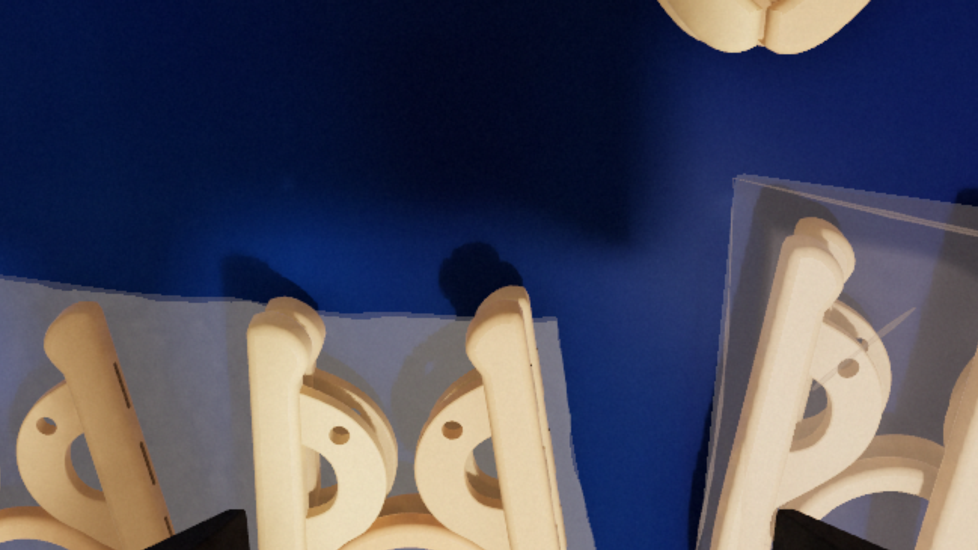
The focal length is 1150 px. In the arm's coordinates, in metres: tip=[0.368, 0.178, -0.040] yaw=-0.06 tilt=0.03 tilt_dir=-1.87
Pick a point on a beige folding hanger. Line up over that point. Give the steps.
Beige folding hanger: pixel (336, 529)
Going straight down, the gripper lands at: (508, 392)
Error right in the image ≈ -0.038 m
Error up in the image ≈ -0.035 m
Image right, in the arm's axes = (cos(yaw), sin(yaw)) = (cos(-0.06), sin(-0.06)) = (0.998, -0.060)
Image up, in the arm's axes = (-sin(yaw), cos(yaw)) = (0.060, 0.998)
Move = error right * image right + error up * image up = -0.038 * (0.998, -0.060) + (-0.035) * (0.060, 0.998) = (-0.040, -0.033) m
Target = tip + move = (0.368, 0.178) + (-0.040, -0.033) = (0.328, 0.145) m
Distance to move = sqrt((-0.040)^2 + (-0.033)^2) = 0.052 m
Lined up before the move (within 0.02 m)? 0.052 >= 0.02, so no
